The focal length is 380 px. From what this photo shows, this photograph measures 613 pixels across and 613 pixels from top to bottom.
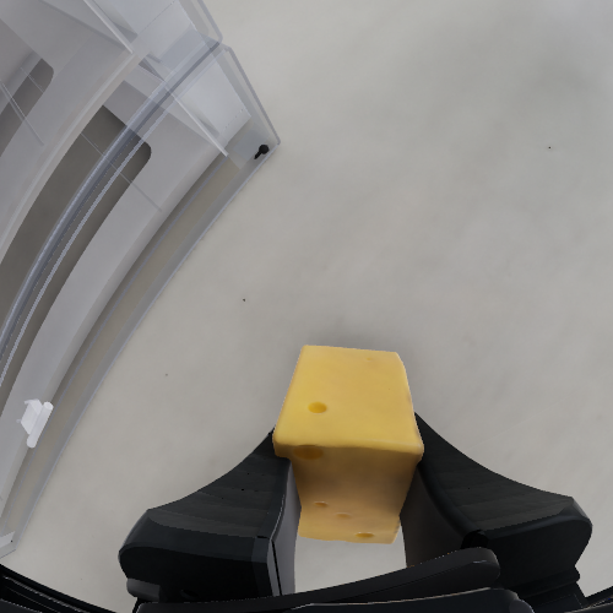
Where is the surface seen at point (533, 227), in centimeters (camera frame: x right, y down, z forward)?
(9.8, -3.4, 14.2)

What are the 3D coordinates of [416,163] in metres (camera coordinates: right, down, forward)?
(0.047, -0.062, 0.153)

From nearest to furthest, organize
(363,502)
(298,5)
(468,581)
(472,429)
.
(468,581) → (363,502) → (472,429) → (298,5)

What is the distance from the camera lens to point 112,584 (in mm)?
174

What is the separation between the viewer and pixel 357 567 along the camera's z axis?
0.149 m

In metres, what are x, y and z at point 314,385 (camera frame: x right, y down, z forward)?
(0.002, 0.021, 0.099)

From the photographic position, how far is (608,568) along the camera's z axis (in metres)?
0.122

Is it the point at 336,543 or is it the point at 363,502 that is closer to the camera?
the point at 363,502

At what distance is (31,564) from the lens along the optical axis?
7.46 inches

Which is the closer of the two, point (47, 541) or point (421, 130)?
point (421, 130)

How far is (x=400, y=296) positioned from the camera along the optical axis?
0.497 feet

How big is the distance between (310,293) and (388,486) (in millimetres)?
90

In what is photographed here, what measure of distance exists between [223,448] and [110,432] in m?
0.066

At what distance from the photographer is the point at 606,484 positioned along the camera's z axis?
12.8 centimetres

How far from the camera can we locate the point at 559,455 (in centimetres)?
13.4

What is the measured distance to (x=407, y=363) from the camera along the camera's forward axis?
15.0 centimetres

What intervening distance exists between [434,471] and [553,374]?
0.102m

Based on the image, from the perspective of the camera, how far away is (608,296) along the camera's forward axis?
0.133 m

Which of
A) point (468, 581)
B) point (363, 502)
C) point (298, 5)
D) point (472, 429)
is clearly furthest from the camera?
point (298, 5)

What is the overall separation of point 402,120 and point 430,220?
49 millimetres

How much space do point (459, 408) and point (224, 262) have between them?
11.9cm

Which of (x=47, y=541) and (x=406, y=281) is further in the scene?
(x=47, y=541)

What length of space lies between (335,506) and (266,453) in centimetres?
3.1
